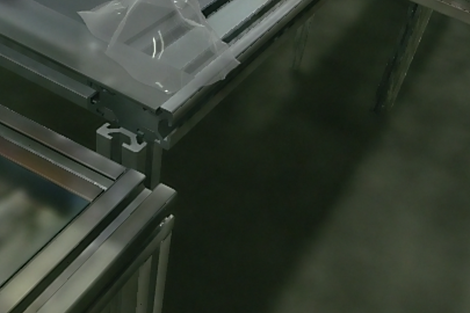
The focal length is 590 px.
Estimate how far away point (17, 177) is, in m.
0.285
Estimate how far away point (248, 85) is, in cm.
167.9
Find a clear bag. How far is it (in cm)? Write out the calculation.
Position in the image: (141, 30)
Edges: (121, 66), (200, 10)
Span in the image = √((200 − 121)² + (66 − 10)²) = 97 px
Actual span ≈ 5.9 cm
Depth = focal length × actual span ÷ span in the image = 590 × 5.9 ÷ 97 = 35.9 cm
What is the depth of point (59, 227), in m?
0.270
